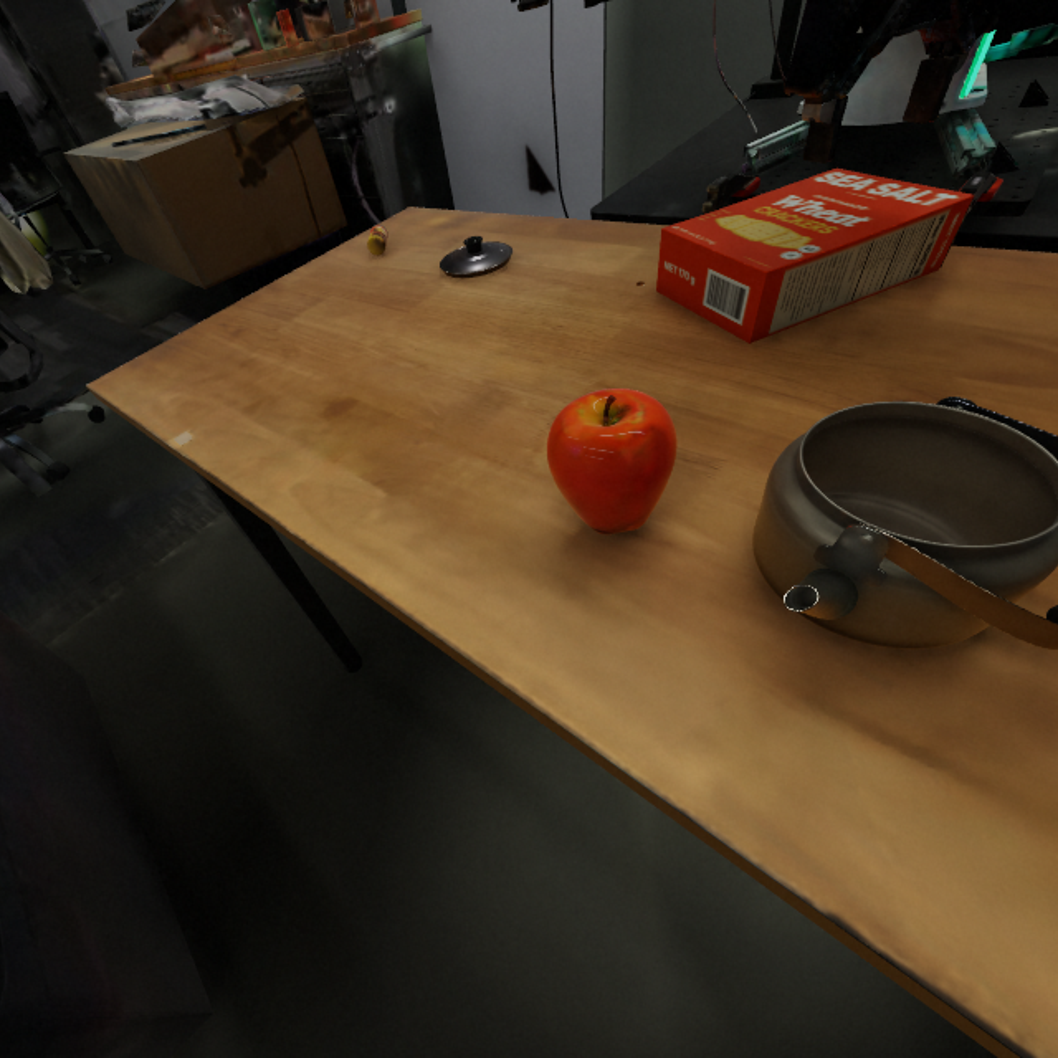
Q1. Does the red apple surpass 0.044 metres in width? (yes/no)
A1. Yes

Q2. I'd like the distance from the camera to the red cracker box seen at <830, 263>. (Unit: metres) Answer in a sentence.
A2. Its depth is about 0.412 metres.

